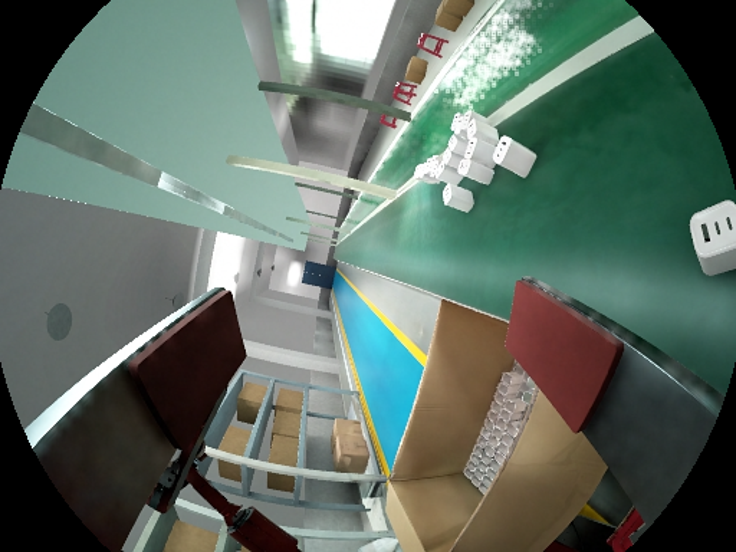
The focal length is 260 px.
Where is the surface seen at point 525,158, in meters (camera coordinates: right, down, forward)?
(0.222, -0.165, 0.295)

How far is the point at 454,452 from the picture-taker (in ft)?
2.06

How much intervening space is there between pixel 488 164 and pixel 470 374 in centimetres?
51.5

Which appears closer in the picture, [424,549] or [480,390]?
[424,549]

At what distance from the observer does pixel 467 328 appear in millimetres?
611

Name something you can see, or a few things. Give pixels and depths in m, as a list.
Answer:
- white charger [454, 197]: 0.452 m

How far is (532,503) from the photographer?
22.8 cm

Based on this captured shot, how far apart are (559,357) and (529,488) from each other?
40.6 cm

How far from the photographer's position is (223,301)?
0.07 metres

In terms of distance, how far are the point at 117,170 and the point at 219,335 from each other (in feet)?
2.13

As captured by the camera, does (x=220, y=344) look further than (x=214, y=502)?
No

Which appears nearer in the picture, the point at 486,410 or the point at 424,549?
the point at 424,549

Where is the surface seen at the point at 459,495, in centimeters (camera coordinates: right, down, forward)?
(26.2, 63.0, 52.7)

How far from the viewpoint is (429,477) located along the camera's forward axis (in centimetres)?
60.9

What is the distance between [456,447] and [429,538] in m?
0.31

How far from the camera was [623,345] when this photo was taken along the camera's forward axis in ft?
0.10

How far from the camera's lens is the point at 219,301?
0.204 ft

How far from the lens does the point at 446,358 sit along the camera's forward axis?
0.60m
